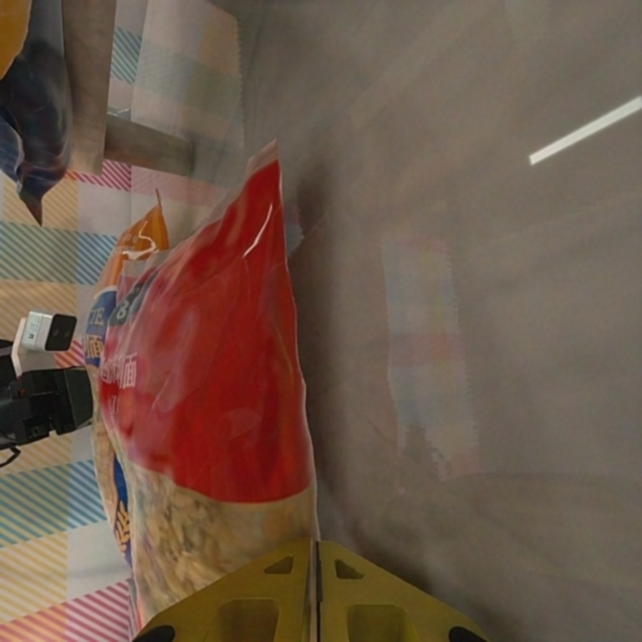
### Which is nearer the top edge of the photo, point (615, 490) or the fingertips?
Point (615, 490).

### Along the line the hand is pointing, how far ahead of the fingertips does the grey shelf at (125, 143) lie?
158 mm.

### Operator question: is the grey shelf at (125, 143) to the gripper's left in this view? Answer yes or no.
Yes.

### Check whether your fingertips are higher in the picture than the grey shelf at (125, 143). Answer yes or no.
No.

